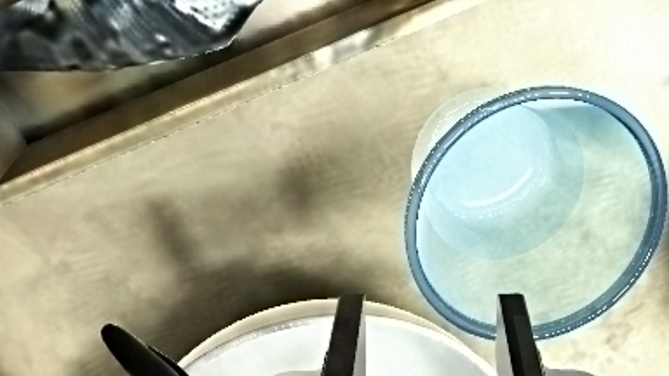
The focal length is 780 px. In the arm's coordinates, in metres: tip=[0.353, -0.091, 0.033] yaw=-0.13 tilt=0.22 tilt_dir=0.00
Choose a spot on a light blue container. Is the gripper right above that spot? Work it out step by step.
Light blue container: at (582, 178)
Where the gripper would land: (367, 183)
Error right in the image ≈ 0.070 m
Error up in the image ≈ 0.006 m
Image right, in the arm's axes = (cos(yaw), sin(yaw)) = (cos(-0.13), sin(-0.13)) = (0.992, -0.130)
Image up, in the arm's axes = (-sin(yaw), cos(yaw)) = (0.130, 0.992)
Move = error right × image right + error up × image up = 0.070 × (0.992, -0.130) + 0.006 × (0.130, 0.992) = (0.070, -0.003) m
Target = tip + move = (0.353, -0.091) + (0.070, -0.003) = (0.423, -0.094) m
Length of the move = √(0.070² + (-0.003)²) = 0.070 m
Lined up (within 0.02 m)? 0.070 ≥ 0.02, so no
